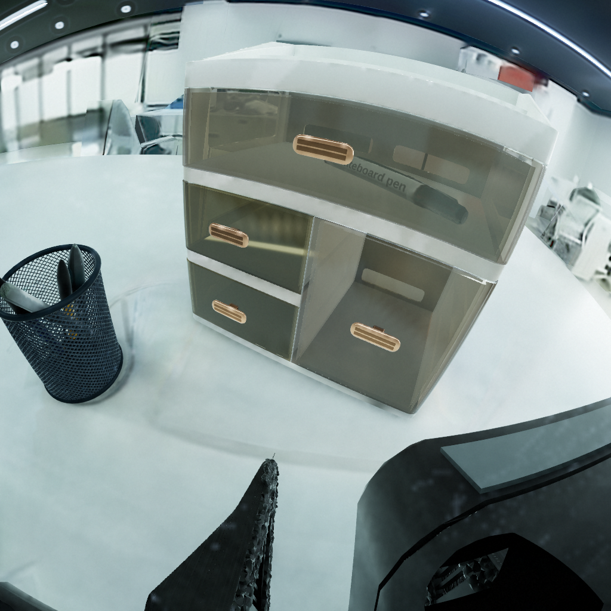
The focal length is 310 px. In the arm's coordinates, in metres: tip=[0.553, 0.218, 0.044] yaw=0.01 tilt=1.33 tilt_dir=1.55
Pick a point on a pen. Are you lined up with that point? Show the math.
Pen: at (21, 300)
Where the gripper would land if lowered vertically: (313, 511)
Offset right in the picture ~ -0.173 m
Offset up in the picture ~ 0.045 m
Picture right, in the arm's axes = (cos(yaw), sin(yaw)) = (cos(0.01), sin(0.01)) = (1.000, 0.010)
Picture up, in the arm's axes = (-sin(yaw), cos(yaw)) = (-0.010, 1.000)
Move = offset right * picture right + offset up * picture up = -0.173 * (1.000, 0.010) + 0.045 * (-0.010, 1.000) = (-0.173, 0.043) m
New position = tip + move = (0.553, 0.218) + (-0.173, 0.043) = (0.380, 0.261) m
Length of the move = sqrt((-0.173)**2 + 0.043**2) = 0.178 m
Lined up (within 0.02 m)? 0.178 >= 0.02, so no
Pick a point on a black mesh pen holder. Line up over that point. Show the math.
Black mesh pen holder: at (77, 381)
Where the gripper would land if lowered vertically: (313, 511)
Offset right in the picture ~ -0.173 m
Offset up in the picture ~ 0.057 m
Picture right, in the arm's axes = (cos(yaw), sin(yaw)) = (cos(0.01), sin(0.01)) = (1.000, 0.010)
Picture up, in the arm's axes = (-sin(yaw), cos(yaw)) = (-0.010, 1.000)
Move = offset right * picture right + offset up * picture up = -0.173 * (1.000, 0.010) + 0.057 * (-0.010, 1.000) = (-0.174, 0.055) m
New position = tip + move = (0.553, 0.218) + (-0.174, 0.055) = (0.379, 0.273) m
Length of the move = sqrt((-0.174)**2 + 0.055**2) = 0.182 m
Lined up before moving (within 0.02 m)? 0.182 >= 0.02, so no
